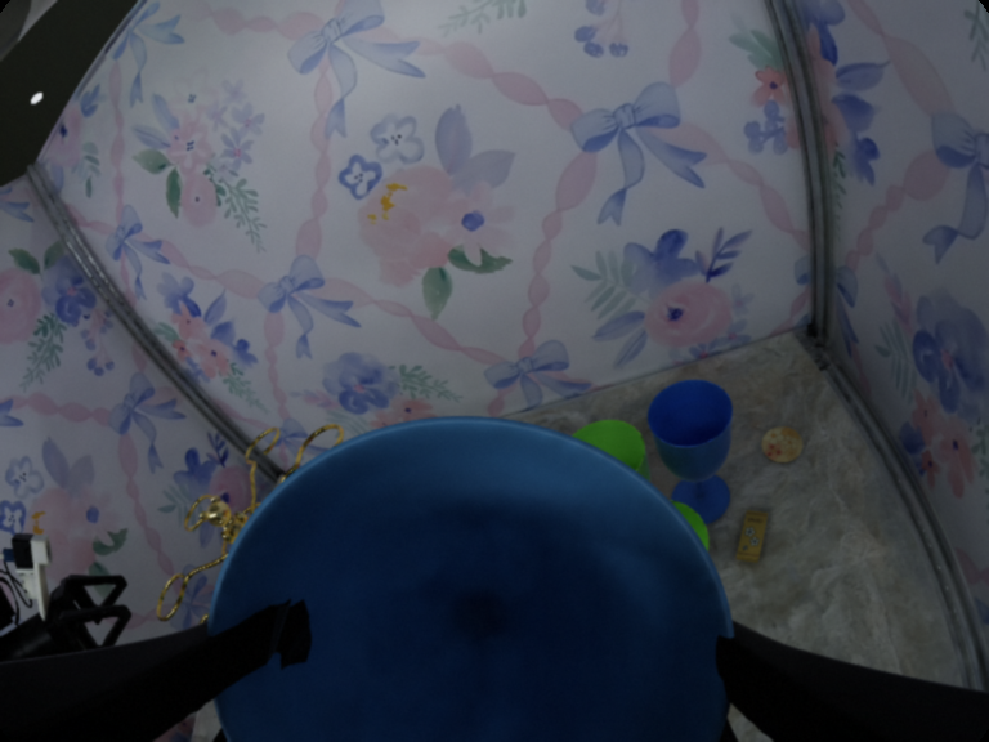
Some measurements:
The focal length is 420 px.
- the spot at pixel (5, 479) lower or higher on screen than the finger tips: higher
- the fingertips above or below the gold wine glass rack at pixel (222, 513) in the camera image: below
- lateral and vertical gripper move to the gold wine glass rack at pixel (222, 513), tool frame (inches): left: 8.6 and down: 3.8
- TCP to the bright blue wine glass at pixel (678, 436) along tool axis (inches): 13.5
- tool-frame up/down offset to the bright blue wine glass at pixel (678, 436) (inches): down: 3.1
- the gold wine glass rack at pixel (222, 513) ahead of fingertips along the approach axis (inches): 7.4
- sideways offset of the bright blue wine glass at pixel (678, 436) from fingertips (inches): right: 8.1
